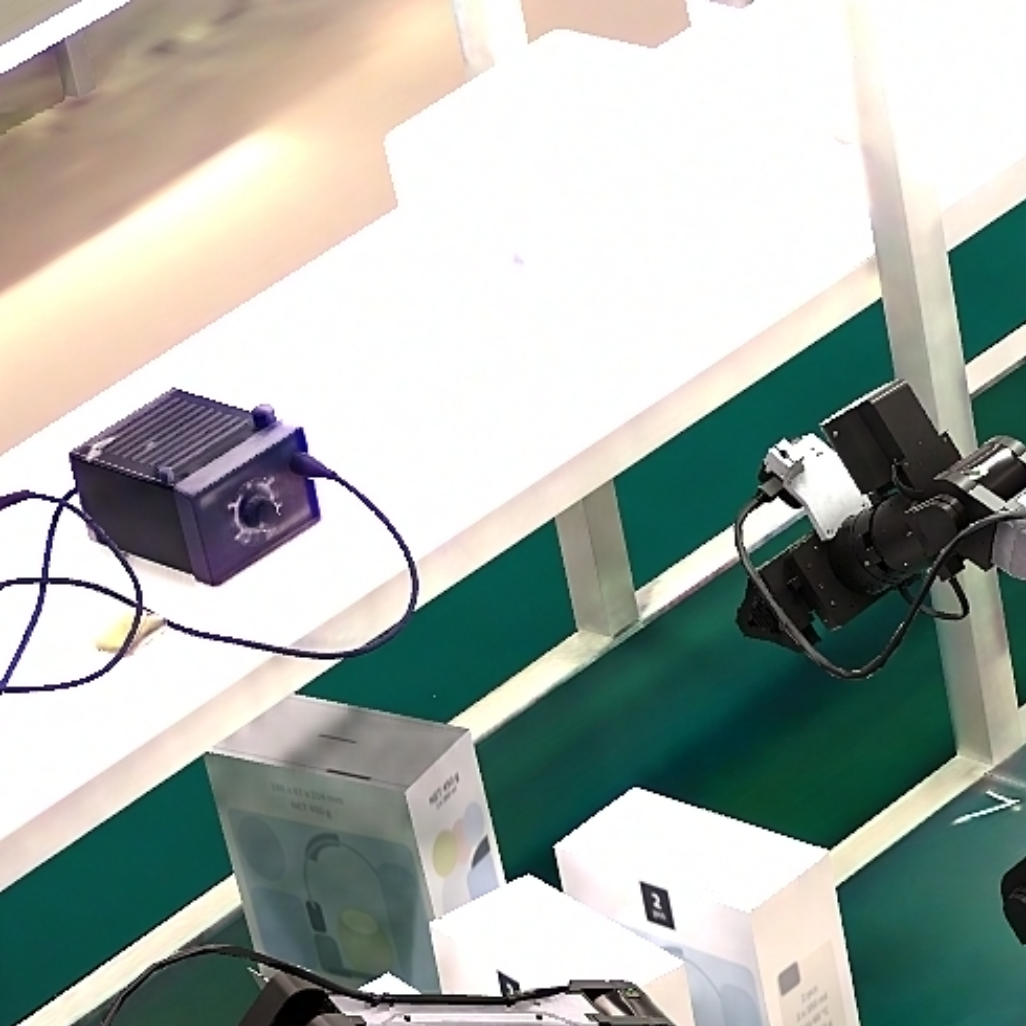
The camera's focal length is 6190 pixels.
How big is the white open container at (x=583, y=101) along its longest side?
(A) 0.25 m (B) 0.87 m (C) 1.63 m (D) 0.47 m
A
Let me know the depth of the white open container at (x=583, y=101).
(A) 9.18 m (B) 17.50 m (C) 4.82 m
C
